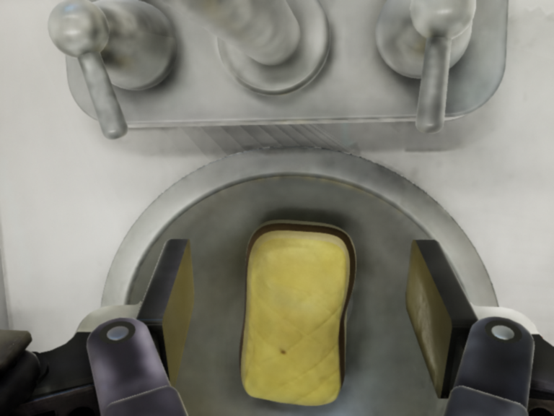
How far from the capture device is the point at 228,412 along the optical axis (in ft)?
0.903

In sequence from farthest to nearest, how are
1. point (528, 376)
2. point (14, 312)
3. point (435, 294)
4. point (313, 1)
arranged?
point (14, 312)
point (313, 1)
point (435, 294)
point (528, 376)

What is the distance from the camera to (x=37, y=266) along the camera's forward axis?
239 mm

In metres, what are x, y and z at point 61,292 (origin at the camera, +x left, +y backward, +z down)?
(0.092, -0.240, 0.036)

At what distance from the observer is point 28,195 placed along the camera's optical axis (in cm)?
23.5

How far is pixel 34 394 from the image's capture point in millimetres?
102

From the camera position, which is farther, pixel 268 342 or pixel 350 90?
pixel 268 342

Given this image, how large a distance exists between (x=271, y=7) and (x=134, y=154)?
4.62 inches

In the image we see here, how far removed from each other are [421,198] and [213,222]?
0.320ft

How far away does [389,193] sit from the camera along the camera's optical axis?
0.698 ft

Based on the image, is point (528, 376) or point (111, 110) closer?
point (528, 376)

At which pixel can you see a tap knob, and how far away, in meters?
[414,43], 0.160 meters

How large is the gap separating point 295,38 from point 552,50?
95mm

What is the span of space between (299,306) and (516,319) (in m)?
0.127

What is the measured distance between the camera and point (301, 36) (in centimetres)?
18.9

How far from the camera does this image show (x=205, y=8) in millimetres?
96

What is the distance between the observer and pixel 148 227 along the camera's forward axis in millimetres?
227

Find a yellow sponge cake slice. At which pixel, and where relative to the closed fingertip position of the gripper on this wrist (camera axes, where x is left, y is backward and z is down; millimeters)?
[305,333], offset (-5, -83, 39)

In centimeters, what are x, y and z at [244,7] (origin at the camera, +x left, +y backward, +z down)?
(0.6, -10.7, -3.8)
